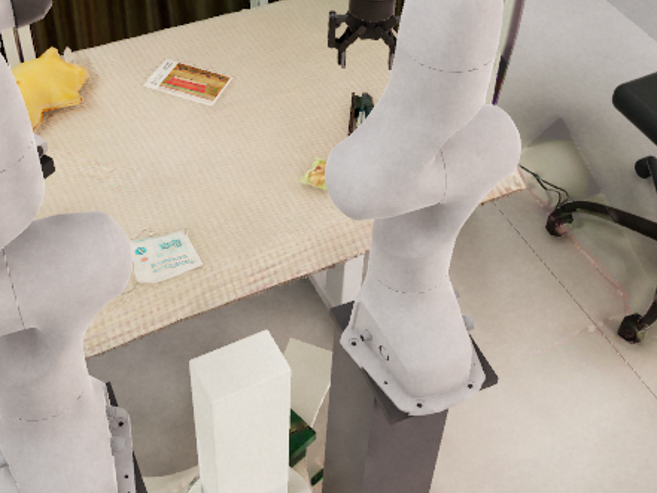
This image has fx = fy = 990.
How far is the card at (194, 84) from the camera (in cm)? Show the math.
True size ≈ 14.1 cm
Edge pixels: (153, 73), (223, 92)
Size in the image = √((223 - 153)² + (92 - 73)²) = 73 px
Depth = focal length × true size / size in the image = 990 × 14.1 / 73 = 191.2 cm
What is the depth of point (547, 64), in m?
3.053
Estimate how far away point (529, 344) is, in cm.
228.7
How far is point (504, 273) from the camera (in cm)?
243.8
